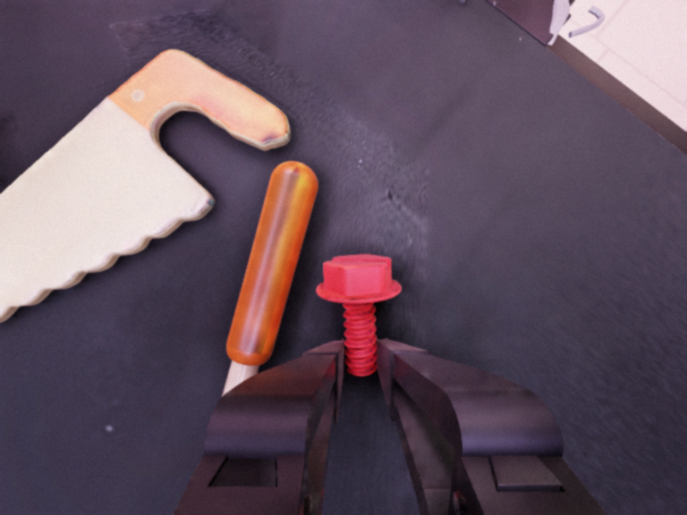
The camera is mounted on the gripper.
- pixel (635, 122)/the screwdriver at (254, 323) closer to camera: screwdriver at (254, 323)
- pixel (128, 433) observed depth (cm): 13.5
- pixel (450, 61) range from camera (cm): 15.5
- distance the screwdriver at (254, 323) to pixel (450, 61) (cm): 15.7
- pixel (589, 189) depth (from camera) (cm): 14.9
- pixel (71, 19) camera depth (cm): 15.5
